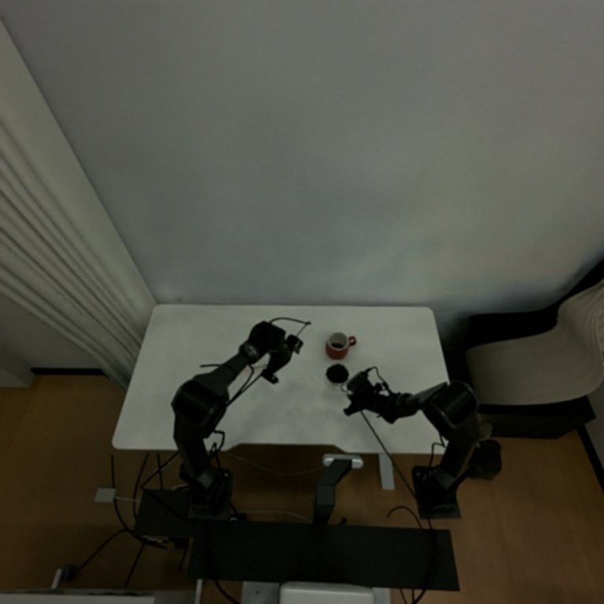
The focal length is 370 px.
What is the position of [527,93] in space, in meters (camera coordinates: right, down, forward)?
(0.551, -0.509, 0.907)

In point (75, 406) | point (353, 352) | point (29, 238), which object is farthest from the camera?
point (75, 406)

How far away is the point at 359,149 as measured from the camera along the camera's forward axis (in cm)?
103.3

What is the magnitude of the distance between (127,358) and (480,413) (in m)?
1.714

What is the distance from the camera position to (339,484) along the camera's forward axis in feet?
6.134

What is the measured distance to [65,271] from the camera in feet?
4.040

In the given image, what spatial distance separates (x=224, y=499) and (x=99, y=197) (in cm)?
98.5

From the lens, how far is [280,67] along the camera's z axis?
2.848 feet

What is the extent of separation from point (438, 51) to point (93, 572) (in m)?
2.319

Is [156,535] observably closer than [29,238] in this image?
Yes

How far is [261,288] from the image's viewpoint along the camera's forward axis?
1.539m

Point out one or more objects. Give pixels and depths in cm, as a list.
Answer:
- red cup [340,336]: 145.2 cm

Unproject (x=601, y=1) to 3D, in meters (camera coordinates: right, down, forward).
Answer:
(0.613, -0.616, 0.760)

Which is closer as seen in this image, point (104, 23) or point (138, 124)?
point (104, 23)

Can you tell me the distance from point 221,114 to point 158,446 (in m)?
1.060

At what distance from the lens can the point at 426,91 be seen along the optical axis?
2.974 ft

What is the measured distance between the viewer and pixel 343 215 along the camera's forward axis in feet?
4.004

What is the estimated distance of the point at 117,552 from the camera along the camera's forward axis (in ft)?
5.591
